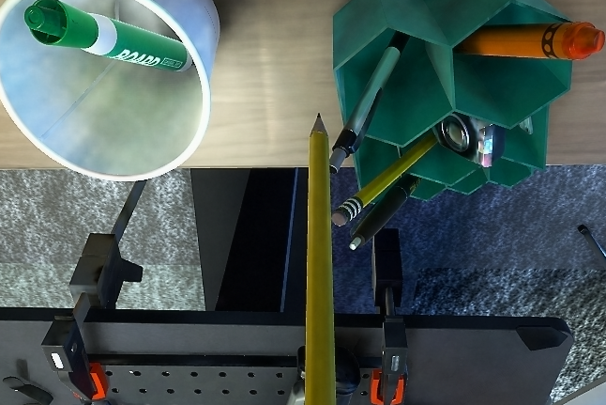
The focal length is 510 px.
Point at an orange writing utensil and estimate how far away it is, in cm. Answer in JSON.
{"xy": [522, 40], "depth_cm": 22.6}
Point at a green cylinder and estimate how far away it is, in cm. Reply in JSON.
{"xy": [129, 45], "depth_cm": 24.0}
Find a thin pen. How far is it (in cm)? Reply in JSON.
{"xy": [362, 116], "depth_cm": 23.9}
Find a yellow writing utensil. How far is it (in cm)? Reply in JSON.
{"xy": [319, 166], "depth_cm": 17.9}
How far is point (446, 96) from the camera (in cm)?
25.1
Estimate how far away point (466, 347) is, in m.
0.45
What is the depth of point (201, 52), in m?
0.22
